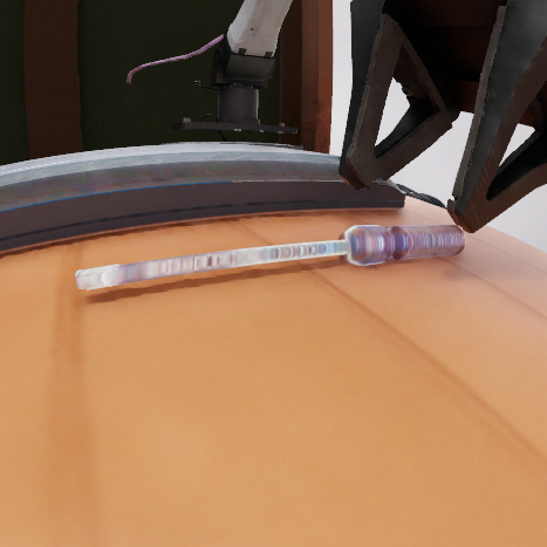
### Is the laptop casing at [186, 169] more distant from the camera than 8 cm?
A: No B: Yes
B

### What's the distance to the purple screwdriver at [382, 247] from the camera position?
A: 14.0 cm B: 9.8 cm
B

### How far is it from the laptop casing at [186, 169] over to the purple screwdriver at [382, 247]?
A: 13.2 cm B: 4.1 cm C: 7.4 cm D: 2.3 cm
C

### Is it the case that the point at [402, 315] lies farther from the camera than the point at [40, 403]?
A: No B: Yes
B

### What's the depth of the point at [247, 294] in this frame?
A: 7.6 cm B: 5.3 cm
A

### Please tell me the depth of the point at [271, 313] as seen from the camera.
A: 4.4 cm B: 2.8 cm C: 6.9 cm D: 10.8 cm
C

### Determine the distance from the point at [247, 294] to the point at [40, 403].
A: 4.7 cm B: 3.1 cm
A

